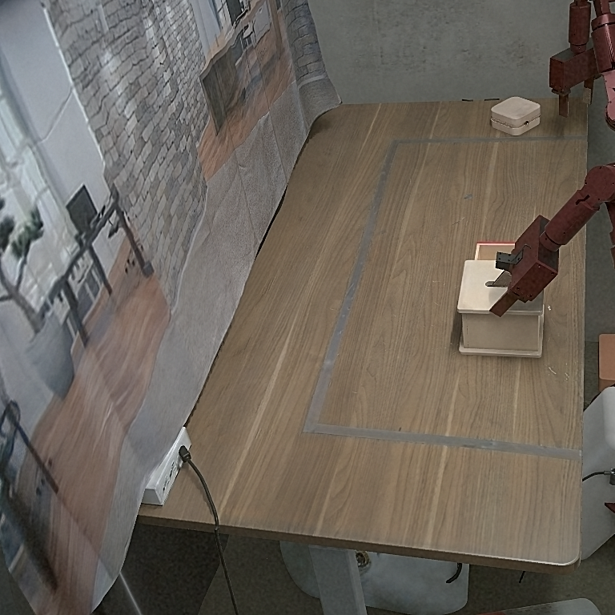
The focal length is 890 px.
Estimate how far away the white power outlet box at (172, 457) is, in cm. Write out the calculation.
True size: about 14.4 cm
Endpoints: (150, 504), (186, 431)
Size in pixels = sqrt((186 - 150)^2 + (504 - 431)^2) = 81 px
Distance = focal length * true size / size in pixels = 890 * 14.4 / 81 = 158.2 cm
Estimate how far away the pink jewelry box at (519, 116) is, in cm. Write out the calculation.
True size: about 12.2 cm
Endpoints: (491, 116), (539, 116)
Size in pixels = 539 - 491 = 48 px
Distance = focal length * true size / size in pixels = 890 * 12.2 / 48 = 226.2 cm
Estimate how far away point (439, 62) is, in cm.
241.7
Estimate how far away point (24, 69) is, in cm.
110.8
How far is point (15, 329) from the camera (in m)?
1.083
